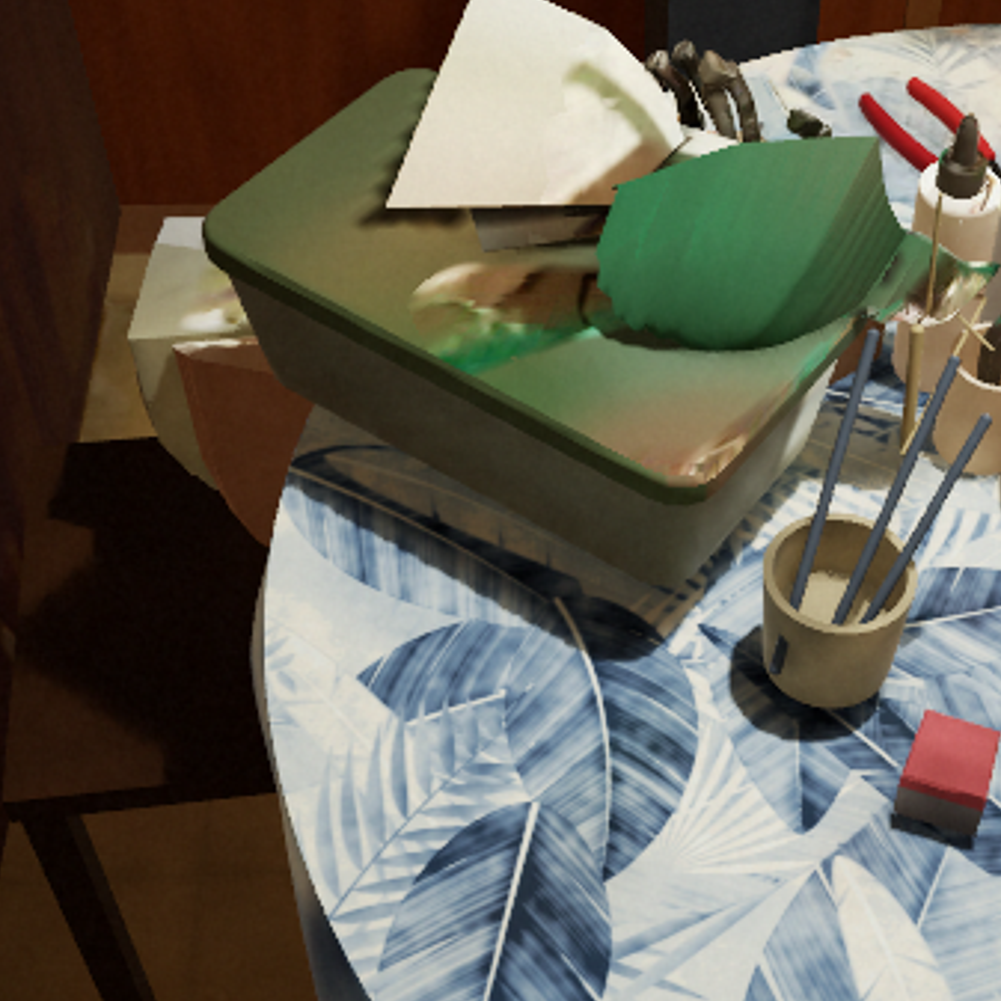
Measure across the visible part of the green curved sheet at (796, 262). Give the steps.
Actual span: about 12.4 cm
Edge pixels: (779, 140), (807, 335)
Span in the image = sqrt((807 - 779)^2 + (335 - 140)^2) = 197 px
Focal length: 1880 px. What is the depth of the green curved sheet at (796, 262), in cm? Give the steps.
Distance from the camera = focal length * actual span / span in the image = 1880 * 12.4 / 197 = 118.3 cm
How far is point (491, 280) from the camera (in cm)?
121.1
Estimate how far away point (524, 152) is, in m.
1.274
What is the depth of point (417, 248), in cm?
122.5
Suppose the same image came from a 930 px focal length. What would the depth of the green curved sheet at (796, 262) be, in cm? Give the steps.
Distance from the camera = focal length * actual span / span in the image = 930 * 12.4 / 197 = 58.5 cm
